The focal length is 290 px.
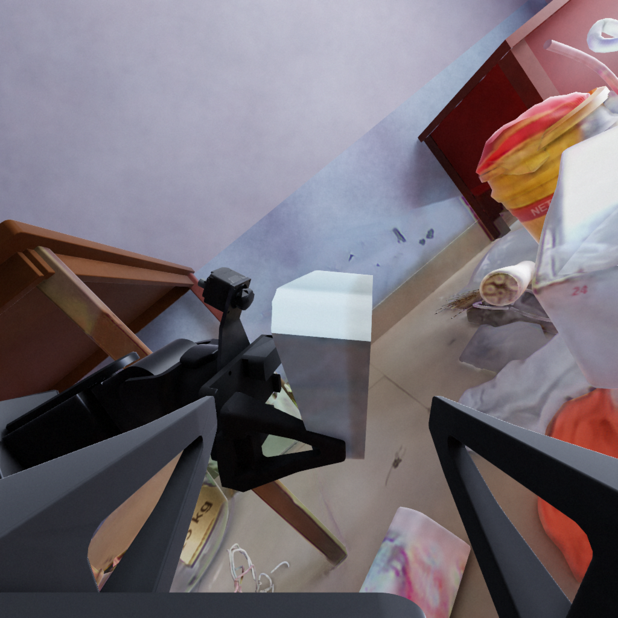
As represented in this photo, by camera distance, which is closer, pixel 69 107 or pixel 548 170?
pixel 548 170

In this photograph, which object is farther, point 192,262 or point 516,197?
point 192,262

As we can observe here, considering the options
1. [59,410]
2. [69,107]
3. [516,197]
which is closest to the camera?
[59,410]

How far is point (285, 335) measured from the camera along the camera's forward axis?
0.144 m

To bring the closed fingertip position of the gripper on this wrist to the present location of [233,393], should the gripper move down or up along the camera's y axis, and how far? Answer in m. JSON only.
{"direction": "down", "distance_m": 0.029}

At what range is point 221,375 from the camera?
0.723ft

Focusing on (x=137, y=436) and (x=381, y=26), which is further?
(x=381, y=26)

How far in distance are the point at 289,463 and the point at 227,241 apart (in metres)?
1.293

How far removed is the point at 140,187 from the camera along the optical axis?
4.303 ft

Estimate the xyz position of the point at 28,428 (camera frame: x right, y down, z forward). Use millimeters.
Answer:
(-277, 118, 291)

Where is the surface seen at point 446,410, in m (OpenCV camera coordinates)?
(0.046, 0.034, 0.098)

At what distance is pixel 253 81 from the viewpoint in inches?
52.47

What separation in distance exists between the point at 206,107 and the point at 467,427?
162.8 centimetres

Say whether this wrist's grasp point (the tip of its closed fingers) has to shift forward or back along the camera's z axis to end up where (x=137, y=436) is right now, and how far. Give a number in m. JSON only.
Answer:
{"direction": "back", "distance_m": 0.043}

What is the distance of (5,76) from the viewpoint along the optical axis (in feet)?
4.048

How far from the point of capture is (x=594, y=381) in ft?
1.308

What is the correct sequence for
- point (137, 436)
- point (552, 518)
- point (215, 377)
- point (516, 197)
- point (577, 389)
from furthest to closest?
1. point (516, 197)
2. point (577, 389)
3. point (552, 518)
4. point (215, 377)
5. point (137, 436)

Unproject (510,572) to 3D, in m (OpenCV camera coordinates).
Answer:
(0.051, 0.066, 0.074)

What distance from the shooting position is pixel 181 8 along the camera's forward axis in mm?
1286

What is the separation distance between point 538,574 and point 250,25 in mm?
1851

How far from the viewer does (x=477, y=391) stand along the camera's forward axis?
66.4 cm

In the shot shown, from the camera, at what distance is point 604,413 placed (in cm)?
42.9

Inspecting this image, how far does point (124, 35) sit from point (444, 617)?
2.059m

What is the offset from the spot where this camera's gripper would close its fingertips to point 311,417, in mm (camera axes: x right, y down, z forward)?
(-4, 26, 64)

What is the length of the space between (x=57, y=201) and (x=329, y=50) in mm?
1393

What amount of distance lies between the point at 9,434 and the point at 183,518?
34.2 cm

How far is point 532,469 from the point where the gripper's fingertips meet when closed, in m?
0.065
